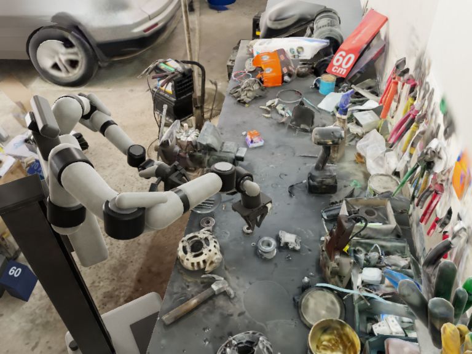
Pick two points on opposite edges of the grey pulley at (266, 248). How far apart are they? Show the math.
Physical size ≈ 6.7 cm
Edge pixels: (266, 236), (266, 259)
Size in the image = 259 - 236 = 23 px
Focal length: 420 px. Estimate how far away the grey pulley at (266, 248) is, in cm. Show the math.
Distance = focal length · physical size / size in the image = 420 · 6.7 / 23 = 122.3 cm
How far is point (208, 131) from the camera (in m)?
1.496
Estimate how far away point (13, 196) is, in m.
1.155
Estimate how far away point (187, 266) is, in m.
1.224
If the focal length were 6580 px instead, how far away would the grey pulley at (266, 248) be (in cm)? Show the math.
Distance = focal length · physical size / size in the image = 6580 · 6.7 / 23 = 1916.8 cm
